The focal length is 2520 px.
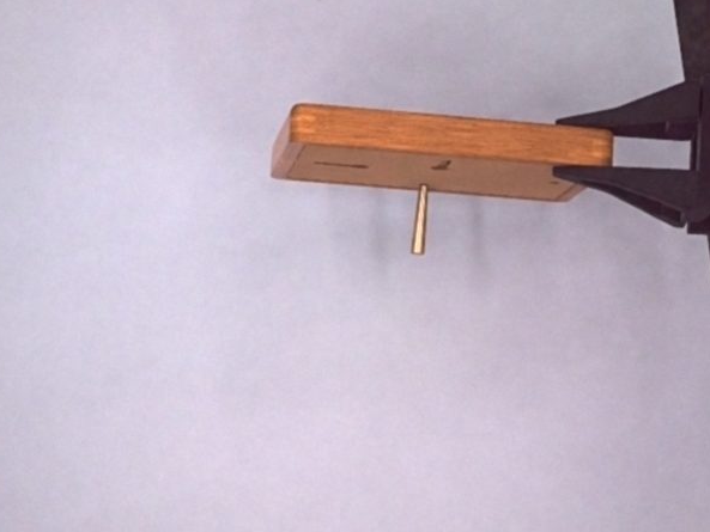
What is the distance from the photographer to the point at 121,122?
1.481 m

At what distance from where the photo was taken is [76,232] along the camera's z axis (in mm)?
1479

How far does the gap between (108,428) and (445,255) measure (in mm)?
223

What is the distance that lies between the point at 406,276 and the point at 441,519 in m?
0.143

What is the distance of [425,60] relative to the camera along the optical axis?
58.21 inches

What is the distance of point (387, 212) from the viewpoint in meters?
1.475

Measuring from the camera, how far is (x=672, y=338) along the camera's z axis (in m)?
1.468

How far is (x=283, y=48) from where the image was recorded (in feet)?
4.858

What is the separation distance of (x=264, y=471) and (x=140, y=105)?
227 millimetres

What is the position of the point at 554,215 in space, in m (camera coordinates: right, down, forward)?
(0.117, -0.029, 1.473)

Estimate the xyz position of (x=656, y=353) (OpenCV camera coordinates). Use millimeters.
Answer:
(176, 51, 1468)

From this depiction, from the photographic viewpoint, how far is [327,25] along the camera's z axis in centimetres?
148.1

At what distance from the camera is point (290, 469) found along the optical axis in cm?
147.1

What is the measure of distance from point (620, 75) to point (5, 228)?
0.373 m
